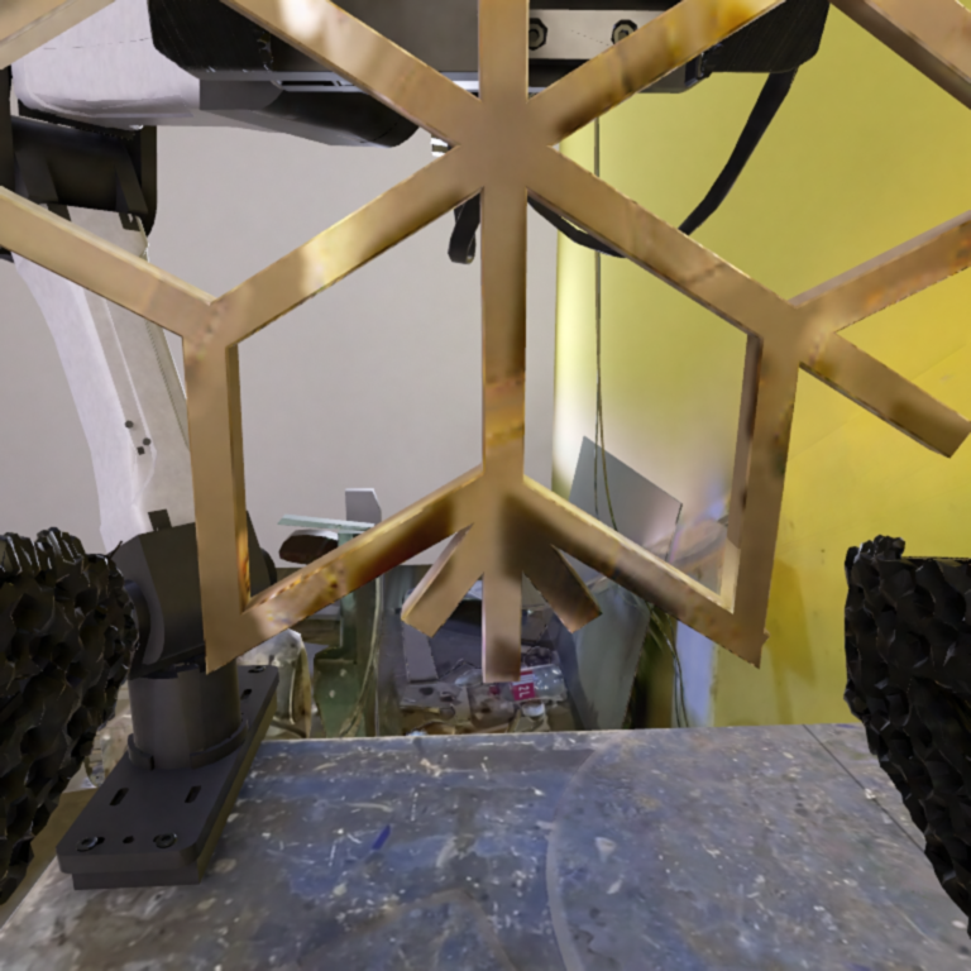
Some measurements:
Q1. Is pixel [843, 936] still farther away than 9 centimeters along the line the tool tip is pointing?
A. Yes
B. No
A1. A.

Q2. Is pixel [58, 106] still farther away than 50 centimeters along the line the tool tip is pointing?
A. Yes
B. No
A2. B.

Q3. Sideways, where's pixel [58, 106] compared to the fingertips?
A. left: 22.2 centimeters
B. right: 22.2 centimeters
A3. A.

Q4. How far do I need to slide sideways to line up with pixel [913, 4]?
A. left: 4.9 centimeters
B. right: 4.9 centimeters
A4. B.

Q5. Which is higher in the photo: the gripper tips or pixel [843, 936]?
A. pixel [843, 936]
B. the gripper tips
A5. B.

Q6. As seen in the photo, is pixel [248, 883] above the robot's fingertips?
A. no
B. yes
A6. A.

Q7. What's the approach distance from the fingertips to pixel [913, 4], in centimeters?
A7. 1.0 centimeters.

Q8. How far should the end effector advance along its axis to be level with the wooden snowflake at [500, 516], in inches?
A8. 0.4 inches.

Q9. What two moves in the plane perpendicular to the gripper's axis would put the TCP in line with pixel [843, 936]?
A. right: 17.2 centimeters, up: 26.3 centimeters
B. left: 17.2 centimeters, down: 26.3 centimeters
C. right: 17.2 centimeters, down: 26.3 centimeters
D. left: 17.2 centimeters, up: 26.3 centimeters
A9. C.

